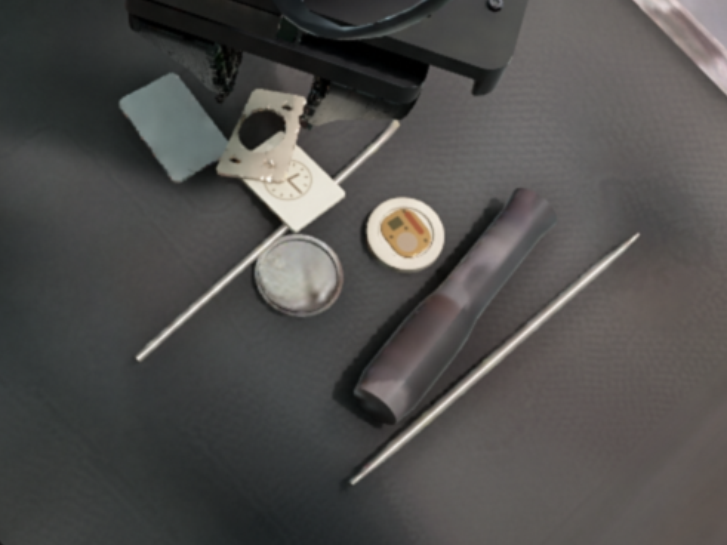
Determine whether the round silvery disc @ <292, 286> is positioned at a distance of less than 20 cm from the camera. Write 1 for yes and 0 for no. 0
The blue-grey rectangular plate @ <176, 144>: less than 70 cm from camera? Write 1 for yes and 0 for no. 1
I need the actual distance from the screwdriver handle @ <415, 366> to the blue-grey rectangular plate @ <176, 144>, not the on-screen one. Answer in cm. Looks like 9.4 cm.
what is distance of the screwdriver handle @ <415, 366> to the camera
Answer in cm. Looks like 47.0 cm.
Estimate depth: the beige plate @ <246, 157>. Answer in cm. I'd say 50.0 cm.
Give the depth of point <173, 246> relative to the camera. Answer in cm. It's roughly 49.1 cm from the lens.
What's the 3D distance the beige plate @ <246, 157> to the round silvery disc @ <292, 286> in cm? It comes to 3.9 cm.
